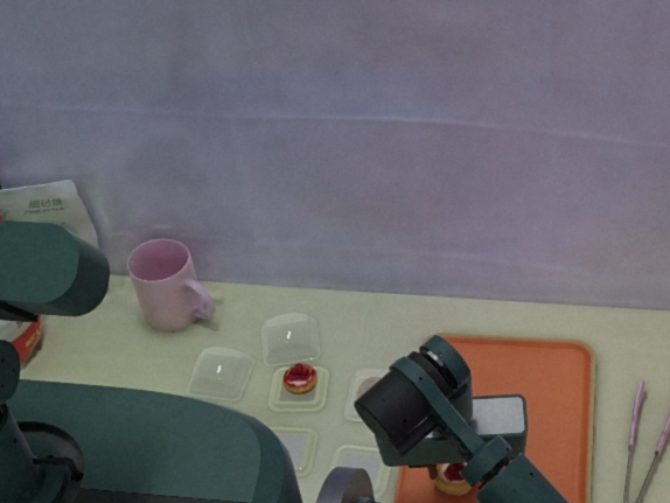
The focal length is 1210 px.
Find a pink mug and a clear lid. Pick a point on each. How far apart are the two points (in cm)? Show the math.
Pink mug: pixel (165, 294), depth ≈ 152.1 cm
Clear lid: pixel (292, 328), depth ≈ 151.7 cm
Offset across the image ≈ 16.6 cm
Depth offset = 152.1 - 151.7 = 0.4 cm
Total distance = √(offset across the image² + depth offset²) = √(16.6² + 0.4²) = 16.6 cm
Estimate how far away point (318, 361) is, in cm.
152.4
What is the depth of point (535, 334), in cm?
153.2
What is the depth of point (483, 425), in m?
1.219
